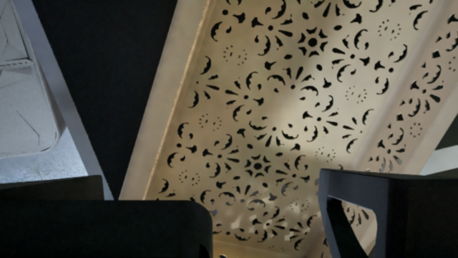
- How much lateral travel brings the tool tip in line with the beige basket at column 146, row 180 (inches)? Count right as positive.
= -1.8
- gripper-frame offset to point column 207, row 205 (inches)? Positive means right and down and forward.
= -0.4, +3.5, +6.0
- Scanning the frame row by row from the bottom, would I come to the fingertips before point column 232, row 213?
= no
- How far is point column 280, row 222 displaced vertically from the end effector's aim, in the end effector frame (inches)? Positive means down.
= +4.4
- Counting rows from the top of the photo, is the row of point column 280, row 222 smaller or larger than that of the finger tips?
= larger
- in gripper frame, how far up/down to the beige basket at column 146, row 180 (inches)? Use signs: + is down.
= +1.6
